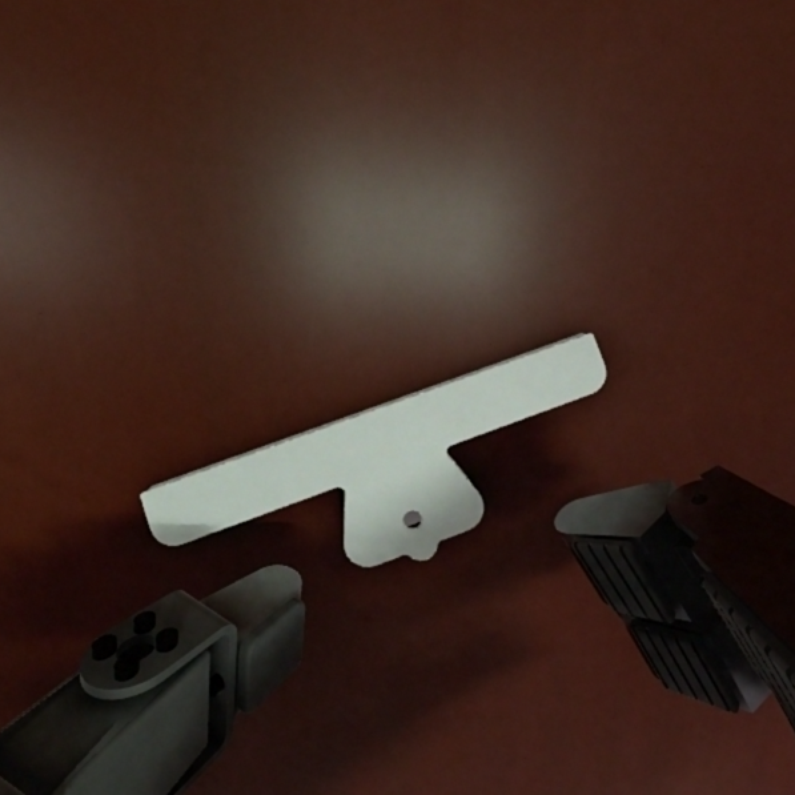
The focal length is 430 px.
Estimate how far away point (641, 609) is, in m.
0.10
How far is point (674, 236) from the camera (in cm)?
14.4
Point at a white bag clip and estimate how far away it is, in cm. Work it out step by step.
Pixel: (404, 462)
Edges: (364, 410), (418, 560)
Size in pixels = √((418 - 364)² + (560 - 410)²) = 159 px
Physical size ≈ 4.9 cm
Depth = focal length · physical size / size in pixels = 430 · 4.9 / 159 = 13.3 cm
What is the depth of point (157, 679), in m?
0.07
